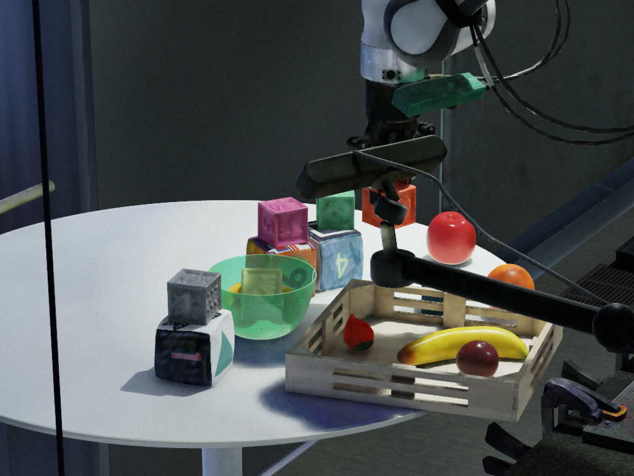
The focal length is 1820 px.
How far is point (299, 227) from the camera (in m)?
2.59
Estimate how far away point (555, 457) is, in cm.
222.7
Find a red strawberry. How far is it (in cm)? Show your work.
Pixel: (354, 331)
Edges: (344, 326), (372, 344)
Span in the image = √((372 − 344)² + (344 − 326)²) = 33 px
True span ≈ 4.4 cm
Depth = focal length × true span ÷ span in the image = 1820 × 4.4 ÷ 33 = 242.7 cm
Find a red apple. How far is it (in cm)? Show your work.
Pixel: (445, 245)
Edges: (451, 211), (451, 264)
Span in the image = 264 − 211 = 53 px
True span ≈ 8.2 cm
Depth = focal length × true span ÷ span in the image = 1820 × 8.2 ÷ 53 = 281.6 cm
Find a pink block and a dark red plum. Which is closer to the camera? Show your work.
Pink block: pixel (288, 227), depth ≈ 257.9 cm
Dark red plum: pixel (486, 361), depth ≈ 231.6 cm
Compare the depths: 231.6 < 257.9
Closer to the camera: dark red plum
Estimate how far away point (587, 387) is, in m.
2.55
